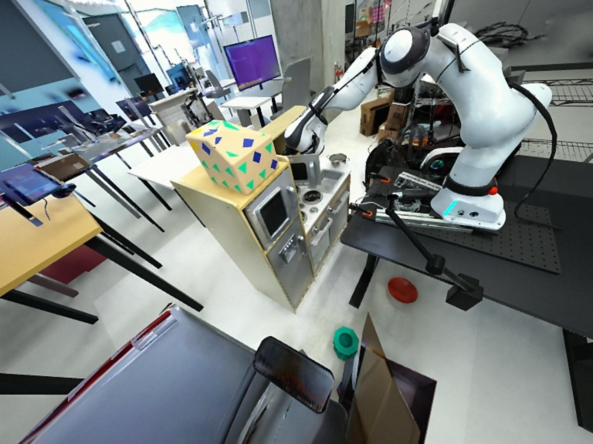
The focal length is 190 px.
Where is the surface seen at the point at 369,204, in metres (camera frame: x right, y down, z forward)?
(0.342, -0.081, 0.883)

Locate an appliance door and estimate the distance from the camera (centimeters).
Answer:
[272,199], 68.5 centimeters

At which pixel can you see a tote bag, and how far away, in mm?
[395, 161], 1678 mm

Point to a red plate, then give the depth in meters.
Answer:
[408, 290], 1.252 meters

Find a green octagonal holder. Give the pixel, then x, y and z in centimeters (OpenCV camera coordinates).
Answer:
(343, 343), at (25.3, 65.9, 102.0)

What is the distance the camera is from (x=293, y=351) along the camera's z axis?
502 millimetres

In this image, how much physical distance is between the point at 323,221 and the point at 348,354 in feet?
2.36

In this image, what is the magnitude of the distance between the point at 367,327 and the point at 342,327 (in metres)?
0.35

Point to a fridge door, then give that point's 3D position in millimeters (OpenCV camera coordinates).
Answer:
[294,263], at (-11, 226, 1031)

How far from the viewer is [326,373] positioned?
463 mm

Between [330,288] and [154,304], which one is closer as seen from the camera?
[330,288]

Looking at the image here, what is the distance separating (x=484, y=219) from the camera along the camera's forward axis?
0.66 m

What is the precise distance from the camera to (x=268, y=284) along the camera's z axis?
1073mm

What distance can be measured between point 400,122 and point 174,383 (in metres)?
2.71

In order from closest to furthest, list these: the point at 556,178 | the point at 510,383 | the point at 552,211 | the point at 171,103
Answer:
1. the point at 552,211
2. the point at 510,383
3. the point at 556,178
4. the point at 171,103

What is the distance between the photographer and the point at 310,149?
2.597 feet

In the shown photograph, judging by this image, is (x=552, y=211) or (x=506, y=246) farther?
(x=552, y=211)

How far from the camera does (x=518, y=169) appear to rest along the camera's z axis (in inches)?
55.94

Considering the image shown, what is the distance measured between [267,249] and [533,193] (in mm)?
1131

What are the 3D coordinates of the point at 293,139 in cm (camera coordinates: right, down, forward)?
(-1.1, -32.6, 74.0)

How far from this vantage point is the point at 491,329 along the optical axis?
1062 mm

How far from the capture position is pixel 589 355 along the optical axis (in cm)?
85.4

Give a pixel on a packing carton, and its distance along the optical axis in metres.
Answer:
(369, 415), 0.555 metres
